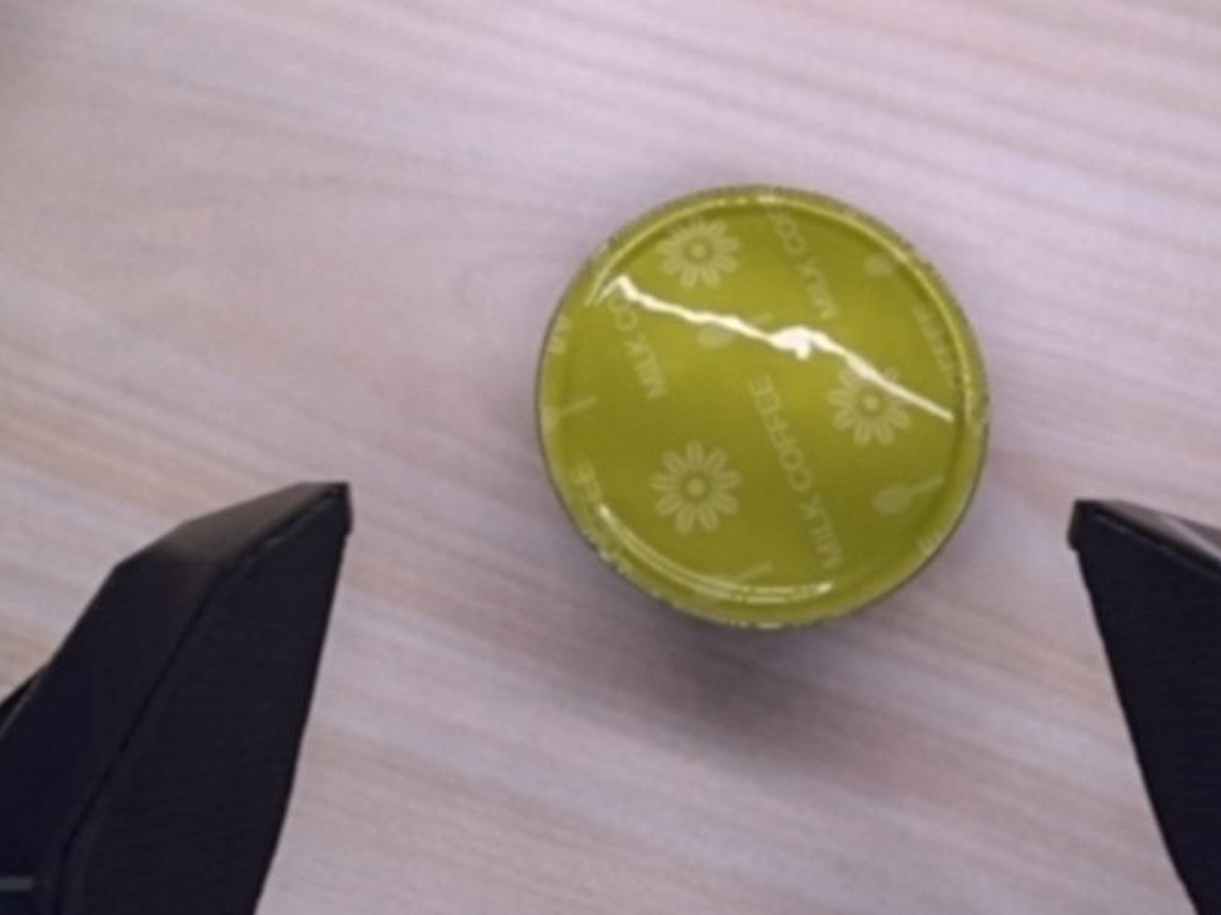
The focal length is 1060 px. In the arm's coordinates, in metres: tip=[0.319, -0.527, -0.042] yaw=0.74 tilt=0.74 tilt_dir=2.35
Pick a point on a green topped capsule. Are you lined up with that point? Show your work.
Green topped capsule: pixel (844, 452)
Spot straight below the gripper: (715, 530)
Gap right in the picture ≈ 0.014 m
Gap up in the picture ≈ 0.008 m
Picture right, in the arm's axes = (cos(yaw), sin(yaw)) = (cos(0.74), sin(0.74)) = (0.738, 0.674)
Picture up, in the arm's axes = (-sin(yaw), cos(yaw)) = (-0.674, 0.738)
Move = gap right × picture right + gap up × picture up = 0.014 × (0.738, 0.674) + 0.008 × (-0.674, 0.738) = (0.005, 0.015) m
New position = tip + move = (0.319, -0.527) + (0.005, 0.015) = (0.324, -0.512) m
Distance to move = √(0.005² + 0.015²) = 0.016 m
Lined up (within 0.02 m)? 0.016 < 0.02, so yes
